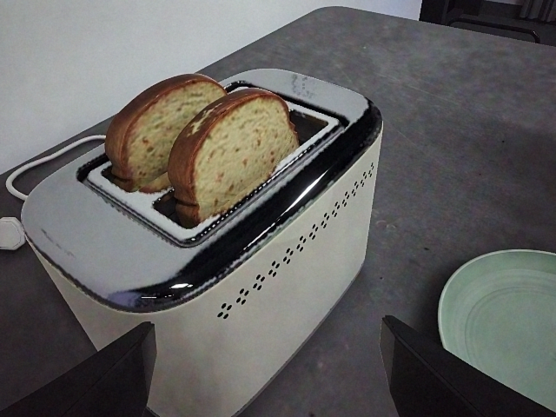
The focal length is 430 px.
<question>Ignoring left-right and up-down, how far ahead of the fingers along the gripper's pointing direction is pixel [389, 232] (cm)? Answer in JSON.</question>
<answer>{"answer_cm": 33.7}</answer>
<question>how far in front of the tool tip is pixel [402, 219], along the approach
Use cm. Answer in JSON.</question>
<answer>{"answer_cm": 35.5}</answer>
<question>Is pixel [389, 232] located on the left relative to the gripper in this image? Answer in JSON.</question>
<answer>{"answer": false}</answer>
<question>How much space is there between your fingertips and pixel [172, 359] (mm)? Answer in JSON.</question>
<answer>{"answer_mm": 139}</answer>
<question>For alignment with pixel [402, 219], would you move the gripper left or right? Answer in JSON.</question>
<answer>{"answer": "right"}</answer>
